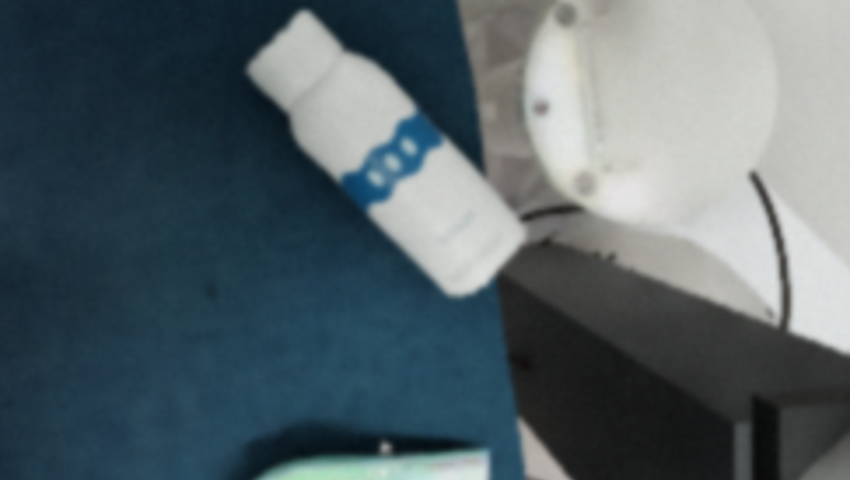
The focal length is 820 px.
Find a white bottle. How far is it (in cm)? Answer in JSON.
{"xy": [379, 127], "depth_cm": 34.6}
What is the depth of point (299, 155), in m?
0.388
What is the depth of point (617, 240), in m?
1.165
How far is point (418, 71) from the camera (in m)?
0.393
